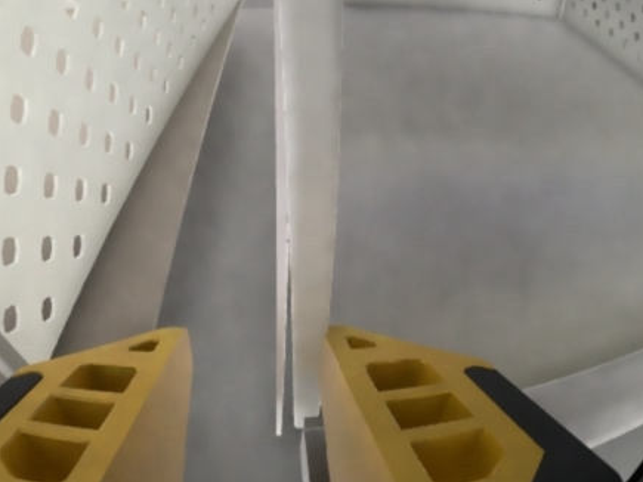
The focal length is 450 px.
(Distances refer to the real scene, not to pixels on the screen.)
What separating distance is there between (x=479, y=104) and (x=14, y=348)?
0.266m

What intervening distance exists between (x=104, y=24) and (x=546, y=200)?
0.662 ft

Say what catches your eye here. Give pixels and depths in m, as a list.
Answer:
- basket (534, 255): 0.170 m

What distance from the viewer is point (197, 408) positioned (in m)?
0.154

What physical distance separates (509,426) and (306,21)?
57mm

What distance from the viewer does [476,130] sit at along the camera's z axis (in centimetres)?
23.5

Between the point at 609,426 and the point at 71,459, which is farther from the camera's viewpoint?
the point at 609,426

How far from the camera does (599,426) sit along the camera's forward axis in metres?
0.102

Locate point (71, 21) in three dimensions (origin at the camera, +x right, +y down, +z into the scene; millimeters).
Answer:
(-75, -65, 108)

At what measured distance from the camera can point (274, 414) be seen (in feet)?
0.511

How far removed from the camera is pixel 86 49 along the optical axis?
0.120 m

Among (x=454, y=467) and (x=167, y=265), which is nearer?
(x=454, y=467)

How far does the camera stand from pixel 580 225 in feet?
0.600

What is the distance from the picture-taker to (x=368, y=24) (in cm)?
35.6

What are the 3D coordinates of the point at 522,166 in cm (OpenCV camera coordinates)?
(10.4, -3.5, 21.3)

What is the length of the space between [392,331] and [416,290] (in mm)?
20

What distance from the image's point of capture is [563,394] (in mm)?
108

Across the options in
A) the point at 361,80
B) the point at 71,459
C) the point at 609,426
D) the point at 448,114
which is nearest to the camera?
the point at 71,459
